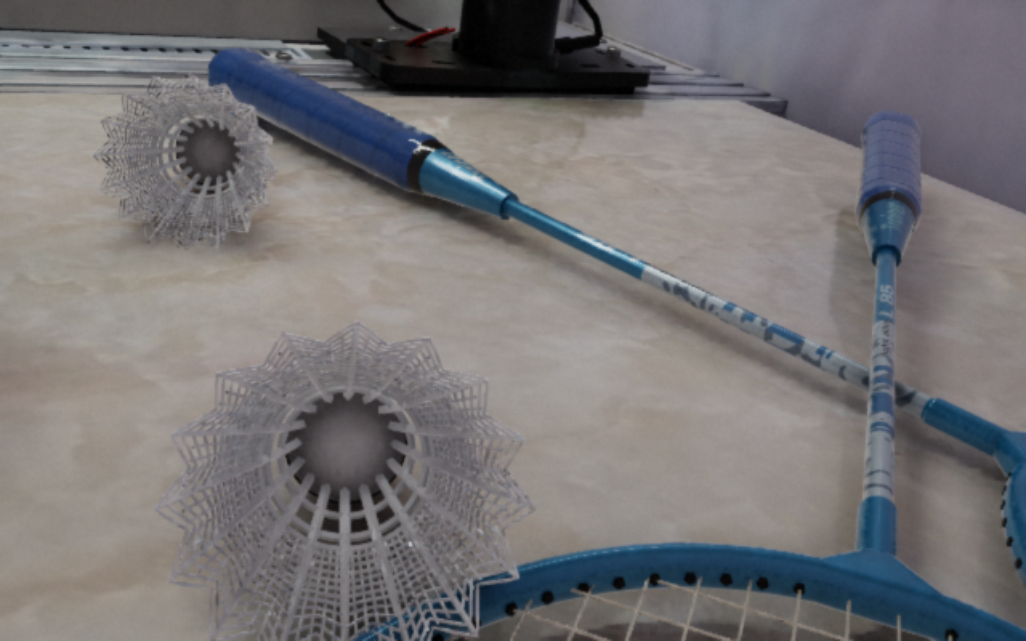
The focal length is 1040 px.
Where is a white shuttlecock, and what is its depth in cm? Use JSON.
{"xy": [207, 141], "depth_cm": 40.8}
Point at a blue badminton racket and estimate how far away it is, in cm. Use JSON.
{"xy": [409, 170], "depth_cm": 43.0}
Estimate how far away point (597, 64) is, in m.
0.702
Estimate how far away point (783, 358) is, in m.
0.345
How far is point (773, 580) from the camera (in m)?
0.212
